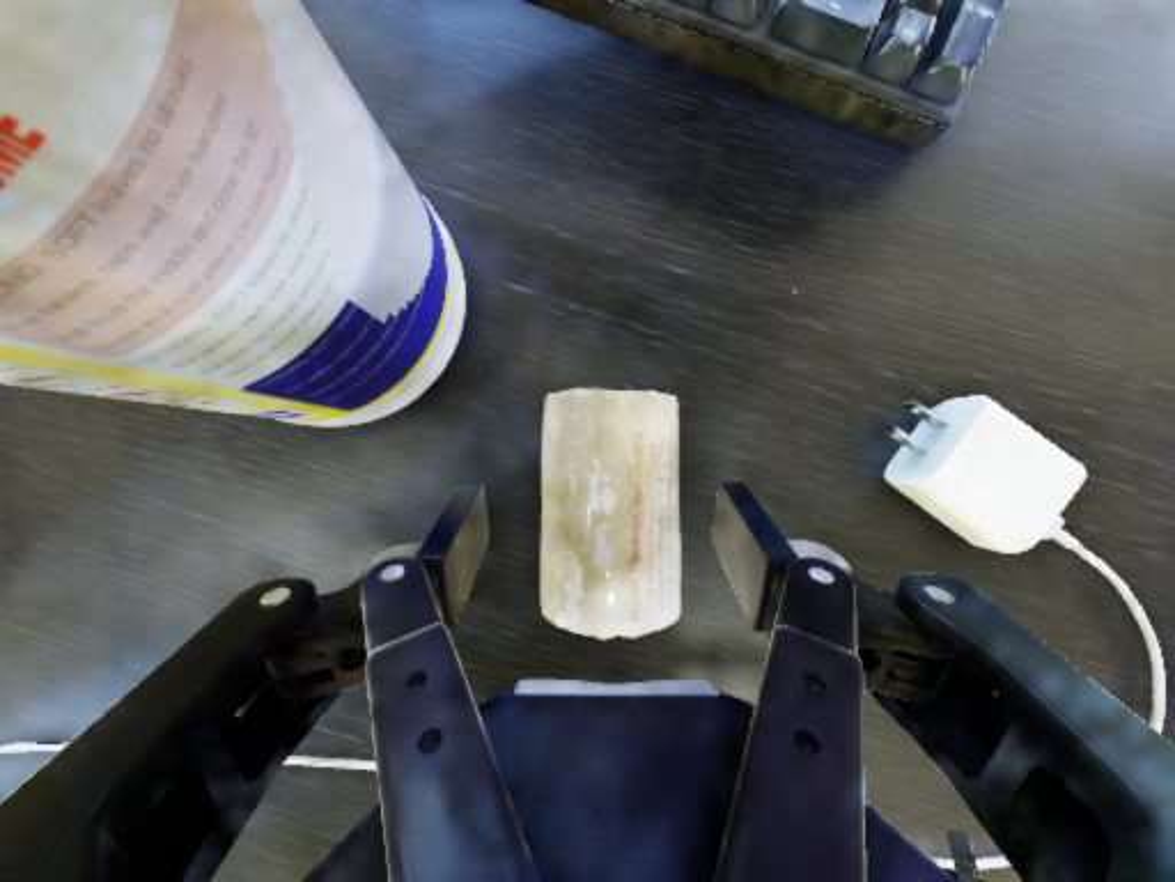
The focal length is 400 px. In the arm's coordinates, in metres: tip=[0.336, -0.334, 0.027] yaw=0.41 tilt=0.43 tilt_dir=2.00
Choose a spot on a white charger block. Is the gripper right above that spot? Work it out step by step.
White charger block: at (981, 458)
Spot straight below the gripper: (597, 489)
Error right in the image ≈ 0.135 m
Error up in the image ≈ 0.013 m
Image right, in the arm's axes = (cos(yaw), sin(yaw)) = (cos(0.41), sin(0.41)) = (0.917, 0.399)
Image up, in the arm's axes = (-sin(yaw), cos(yaw)) = (-0.399, 0.917)
Move = error right × image right + error up × image up = 0.135 × (0.917, 0.399) + 0.013 × (-0.399, 0.917) = (0.119, 0.066) m
Goal = tip + move = (0.336, -0.334) + (0.119, 0.066) = (0.455, -0.268) m
Distance to move = √(0.119² + 0.066²) = 0.136 m
Lined up (within 0.02 m)? 0.136 ≥ 0.02, so no
